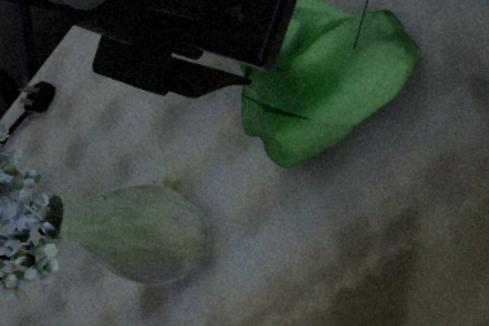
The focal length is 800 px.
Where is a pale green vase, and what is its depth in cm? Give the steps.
Location: (120, 235)
Edge pixels: (72, 242), (206, 229)
Size in the image = √((206 − 72)² + (242 − 229)²) = 135 px
True size ≈ 11.6 cm
Depth = focal length × true size / size in the image = 800 × 11.6 / 135 = 68.7 cm
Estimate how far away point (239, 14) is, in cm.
40.1
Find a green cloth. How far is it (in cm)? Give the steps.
Location: (312, 96)
Edge pixels: (252, 137), (386, 10)
Size in the image = √((386 − 252)² + (137 − 10)²) = 185 px
True size ≈ 13.1 cm
Depth = focal length × true size / size in the image = 800 × 13.1 / 185 = 56.6 cm
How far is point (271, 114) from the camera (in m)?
0.55
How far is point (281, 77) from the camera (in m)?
0.55
